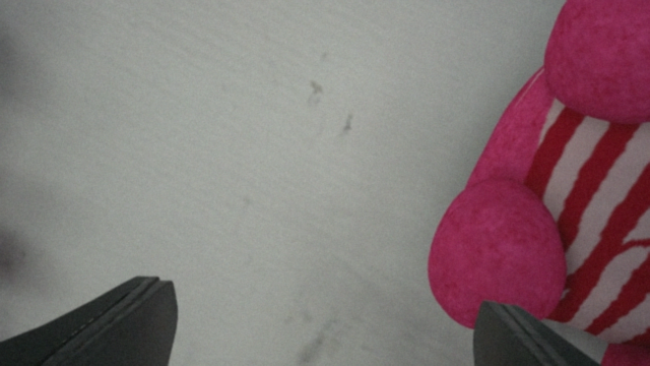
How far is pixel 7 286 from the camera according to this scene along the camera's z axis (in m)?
0.278

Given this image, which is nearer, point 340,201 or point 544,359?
point 544,359

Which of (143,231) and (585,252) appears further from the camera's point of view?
(143,231)

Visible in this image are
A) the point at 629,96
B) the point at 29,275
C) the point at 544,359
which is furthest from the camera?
the point at 29,275

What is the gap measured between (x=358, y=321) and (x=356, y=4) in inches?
4.44

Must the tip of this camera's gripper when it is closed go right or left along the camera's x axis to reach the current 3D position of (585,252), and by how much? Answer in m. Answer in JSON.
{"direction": "right", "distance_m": 0.071}

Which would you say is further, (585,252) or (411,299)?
(411,299)

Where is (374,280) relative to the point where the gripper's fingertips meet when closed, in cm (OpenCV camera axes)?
(1.7, 1.4, 11.7)

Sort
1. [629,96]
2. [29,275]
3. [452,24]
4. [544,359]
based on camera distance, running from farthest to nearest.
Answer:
[29,275] > [452,24] > [629,96] > [544,359]

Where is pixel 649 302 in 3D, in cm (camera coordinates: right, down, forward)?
(8.6, 3.2, 19.5)

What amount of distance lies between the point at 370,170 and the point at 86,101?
0.354 ft

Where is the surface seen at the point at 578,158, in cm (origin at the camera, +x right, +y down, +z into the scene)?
(7.0, -0.7, 20.3)

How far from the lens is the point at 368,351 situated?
263 mm

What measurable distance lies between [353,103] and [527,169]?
72 mm

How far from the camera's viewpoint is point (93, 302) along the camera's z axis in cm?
12.7

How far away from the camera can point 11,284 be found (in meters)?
0.278

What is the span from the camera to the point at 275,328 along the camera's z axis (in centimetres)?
26.7

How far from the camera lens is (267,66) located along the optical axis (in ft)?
0.860

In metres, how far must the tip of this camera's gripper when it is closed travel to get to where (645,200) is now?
0.099

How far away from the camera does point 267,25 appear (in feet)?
0.857

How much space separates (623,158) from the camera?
198mm

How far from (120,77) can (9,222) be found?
0.229ft

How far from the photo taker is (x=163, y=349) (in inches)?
5.75

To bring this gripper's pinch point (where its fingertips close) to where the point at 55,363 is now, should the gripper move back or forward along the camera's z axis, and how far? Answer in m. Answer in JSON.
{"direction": "back", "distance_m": 0.047}

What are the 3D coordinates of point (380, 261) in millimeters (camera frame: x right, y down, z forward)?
(20, 28, 261)

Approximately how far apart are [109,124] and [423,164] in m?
0.116

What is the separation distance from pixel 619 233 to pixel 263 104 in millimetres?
128
